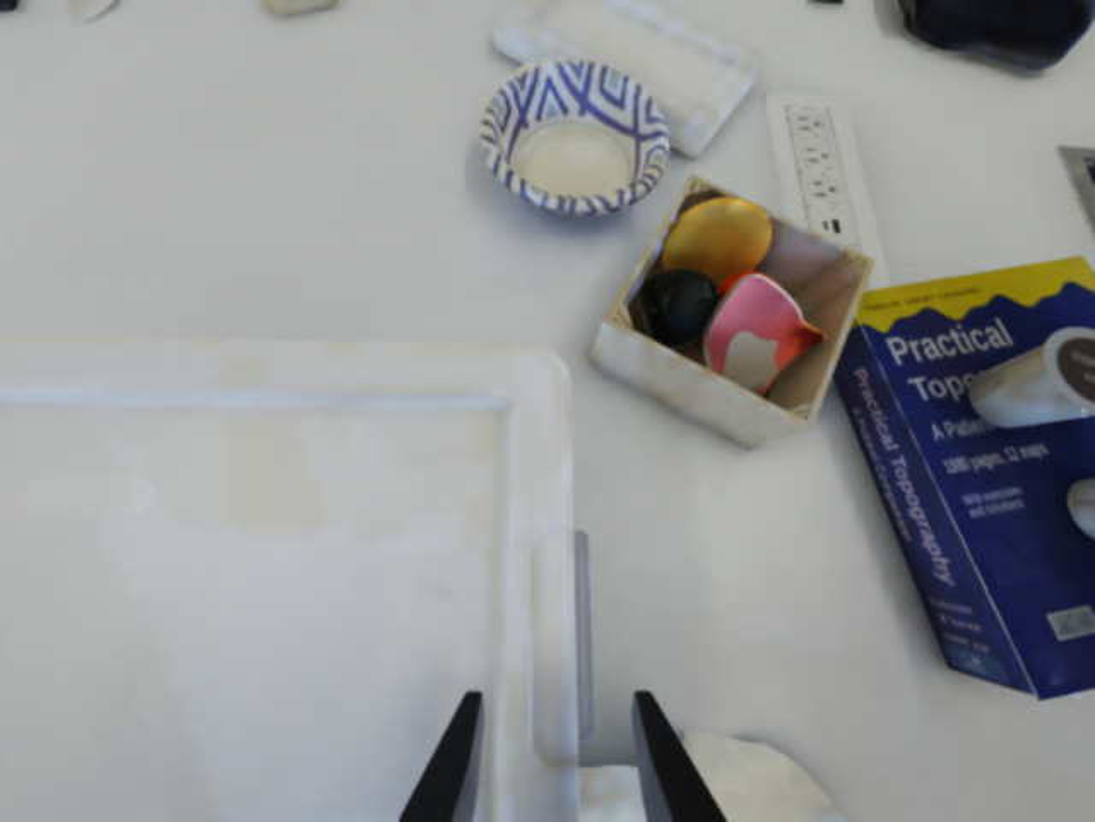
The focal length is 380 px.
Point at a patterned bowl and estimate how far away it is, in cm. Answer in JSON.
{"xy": [603, 124], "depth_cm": 33.8}
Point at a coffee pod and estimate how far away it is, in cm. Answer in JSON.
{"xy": [1054, 367], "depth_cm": 19.8}
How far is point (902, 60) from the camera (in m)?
0.392
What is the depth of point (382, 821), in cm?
11.1
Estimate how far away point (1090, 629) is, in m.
0.203
